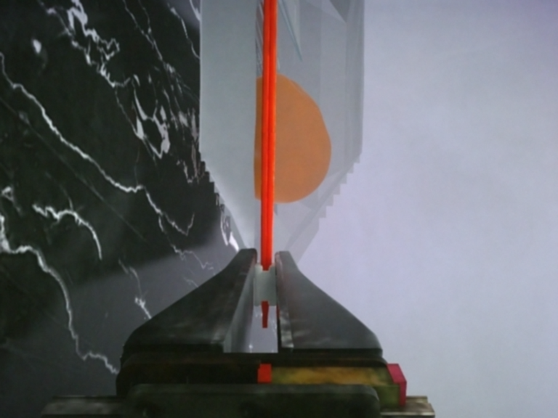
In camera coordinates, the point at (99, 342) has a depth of 17.8 cm.
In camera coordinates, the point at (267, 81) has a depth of 18.0 cm.
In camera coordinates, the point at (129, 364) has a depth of 10.8 cm.
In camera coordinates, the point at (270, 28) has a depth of 17.9 cm.
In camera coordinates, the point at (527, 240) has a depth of 53.9 cm.
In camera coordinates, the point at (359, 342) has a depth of 11.7 cm.
